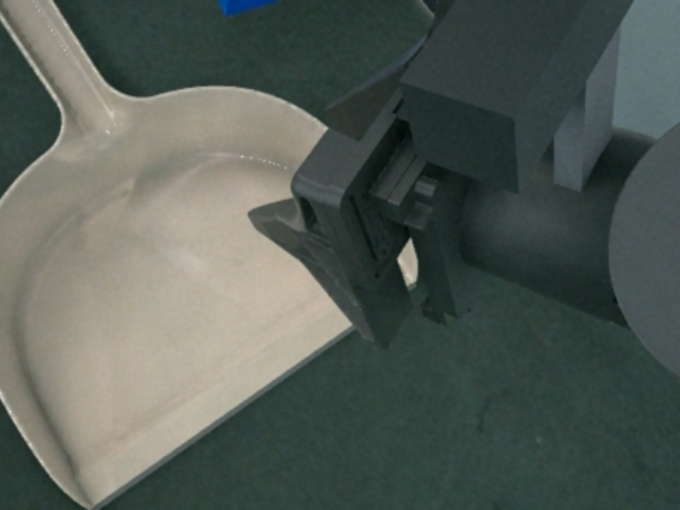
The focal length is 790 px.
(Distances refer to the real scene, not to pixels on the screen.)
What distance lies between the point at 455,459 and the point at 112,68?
322 mm

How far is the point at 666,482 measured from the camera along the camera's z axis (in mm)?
472

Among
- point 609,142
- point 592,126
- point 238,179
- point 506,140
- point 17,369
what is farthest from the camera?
point 238,179

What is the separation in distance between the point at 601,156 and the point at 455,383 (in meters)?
0.273

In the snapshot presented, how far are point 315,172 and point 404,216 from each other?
27 mm

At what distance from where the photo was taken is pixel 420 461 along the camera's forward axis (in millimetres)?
452

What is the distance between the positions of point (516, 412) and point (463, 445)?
0.039 m

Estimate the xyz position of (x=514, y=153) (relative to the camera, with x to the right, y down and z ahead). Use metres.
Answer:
(0.034, -0.020, 0.155)

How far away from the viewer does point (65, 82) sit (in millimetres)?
445

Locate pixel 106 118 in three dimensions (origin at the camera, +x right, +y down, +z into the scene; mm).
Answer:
(-129, -76, 446)

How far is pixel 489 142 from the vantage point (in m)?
0.156

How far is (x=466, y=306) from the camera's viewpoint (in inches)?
10.73

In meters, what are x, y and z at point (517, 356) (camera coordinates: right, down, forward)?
(0.109, 0.062, 0.484)

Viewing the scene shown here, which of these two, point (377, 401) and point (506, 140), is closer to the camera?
point (506, 140)

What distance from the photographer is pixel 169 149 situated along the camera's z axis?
48.1 centimetres

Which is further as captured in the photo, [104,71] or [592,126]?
[104,71]

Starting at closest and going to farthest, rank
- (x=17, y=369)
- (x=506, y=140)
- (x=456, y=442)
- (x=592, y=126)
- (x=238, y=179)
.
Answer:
(x=506, y=140), (x=592, y=126), (x=17, y=369), (x=456, y=442), (x=238, y=179)

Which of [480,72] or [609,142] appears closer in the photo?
[480,72]

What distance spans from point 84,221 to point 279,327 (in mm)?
130

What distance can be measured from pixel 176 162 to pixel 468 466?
0.252 metres

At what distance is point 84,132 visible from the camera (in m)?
0.440

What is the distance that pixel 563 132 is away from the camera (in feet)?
0.653

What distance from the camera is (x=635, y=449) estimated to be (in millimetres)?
476
